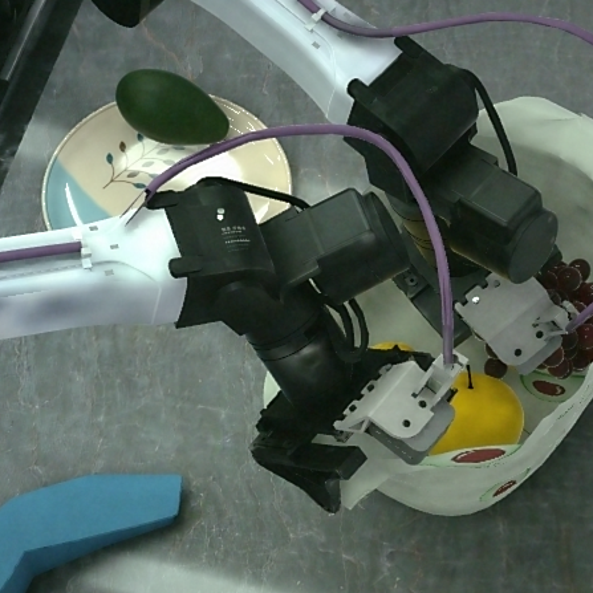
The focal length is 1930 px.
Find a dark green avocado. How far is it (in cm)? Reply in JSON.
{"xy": [195, 118], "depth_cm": 162.6}
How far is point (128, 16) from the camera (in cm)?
141.2
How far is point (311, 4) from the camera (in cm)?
131.7
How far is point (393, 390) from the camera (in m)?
1.248
